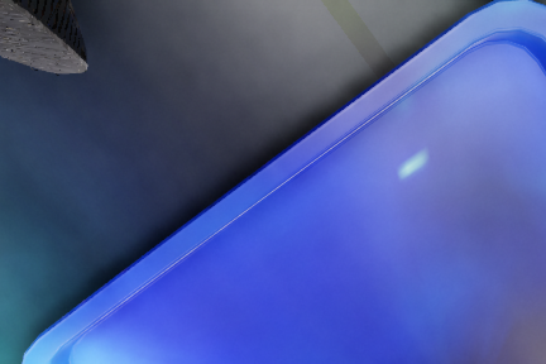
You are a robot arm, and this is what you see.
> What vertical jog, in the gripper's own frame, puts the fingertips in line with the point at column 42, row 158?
The gripper's vertical error to the point at column 42, row 158, expressed in its own frame, is 27 millimetres up.
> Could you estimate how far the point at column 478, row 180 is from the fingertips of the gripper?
Distance from the claw tips to the point at column 478, row 180 is estimated at 138 millimetres.
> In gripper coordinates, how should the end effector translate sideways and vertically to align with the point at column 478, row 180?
The sideways and vertical offset from the gripper's axis to the point at column 478, row 180 is 121 millimetres right and 20 millimetres up.
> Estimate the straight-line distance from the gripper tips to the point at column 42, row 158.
Measured at the fingertips, my distance to the point at column 42, row 158 is 60 millimetres.
